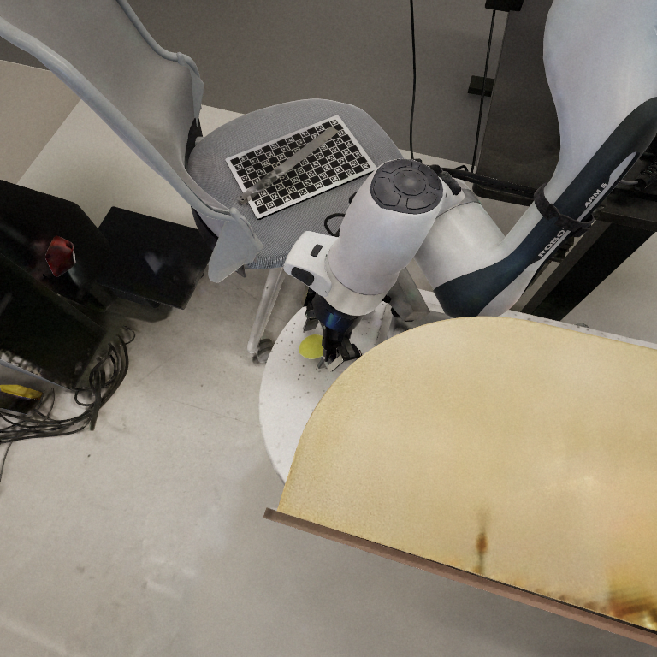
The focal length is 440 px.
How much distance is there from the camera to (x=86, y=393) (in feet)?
4.289

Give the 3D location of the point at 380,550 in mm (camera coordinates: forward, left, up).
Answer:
(239, -28, -121)

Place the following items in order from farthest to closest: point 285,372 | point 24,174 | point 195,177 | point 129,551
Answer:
point 24,174
point 129,551
point 195,177
point 285,372

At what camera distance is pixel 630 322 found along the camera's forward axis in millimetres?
1315

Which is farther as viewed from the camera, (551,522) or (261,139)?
(261,139)

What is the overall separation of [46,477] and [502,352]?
53.66 inches

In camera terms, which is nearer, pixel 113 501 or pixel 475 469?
pixel 475 469

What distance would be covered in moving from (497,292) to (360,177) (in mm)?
643

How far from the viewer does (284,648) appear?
1.039 m

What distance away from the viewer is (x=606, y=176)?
361 mm

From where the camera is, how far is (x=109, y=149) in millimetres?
1683

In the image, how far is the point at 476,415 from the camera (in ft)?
0.840

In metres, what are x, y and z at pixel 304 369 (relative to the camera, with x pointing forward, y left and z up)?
(0.709, 0.038, -0.067)

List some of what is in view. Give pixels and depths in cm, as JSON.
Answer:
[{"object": "calibration board", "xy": [296, 189], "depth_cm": 98.3}, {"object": "chair", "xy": [53, 32], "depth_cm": 70.1}, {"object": "metal rule", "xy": [318, 140], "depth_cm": 103.9}]

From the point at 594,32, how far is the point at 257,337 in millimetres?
1043

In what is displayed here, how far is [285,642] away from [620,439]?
1.086 meters

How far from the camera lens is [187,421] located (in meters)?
1.260

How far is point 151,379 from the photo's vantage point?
1.314 meters
